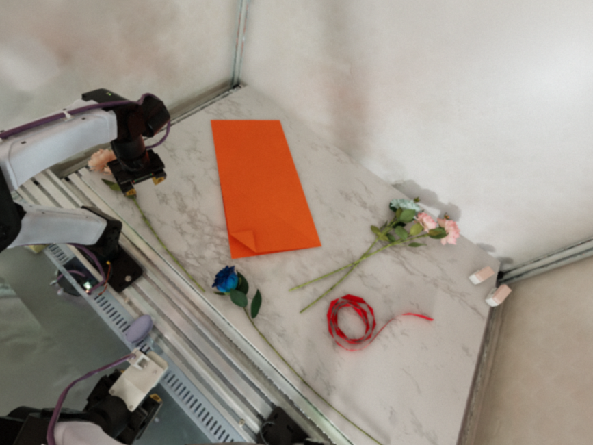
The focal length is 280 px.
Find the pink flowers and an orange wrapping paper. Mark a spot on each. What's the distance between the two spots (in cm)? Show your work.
Pink flowers: pixel (442, 232), depth ≈ 85.7 cm
Orange wrapping paper: pixel (278, 213), depth ≈ 84.8 cm
Gap across the image ≈ 49.6 cm
Depth gap = 85.7 - 84.8 = 0.9 cm
Distance = sqrt(gap across the image^2 + depth gap^2) = sqrt(49.6^2 + 0.9^2) = 49.6 cm
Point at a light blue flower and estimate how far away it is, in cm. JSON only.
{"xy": [407, 213], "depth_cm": 88.5}
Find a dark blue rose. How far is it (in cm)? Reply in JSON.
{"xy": [240, 283], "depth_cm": 65.4}
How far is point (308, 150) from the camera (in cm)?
103.3
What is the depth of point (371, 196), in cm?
97.0
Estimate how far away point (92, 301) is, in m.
0.63
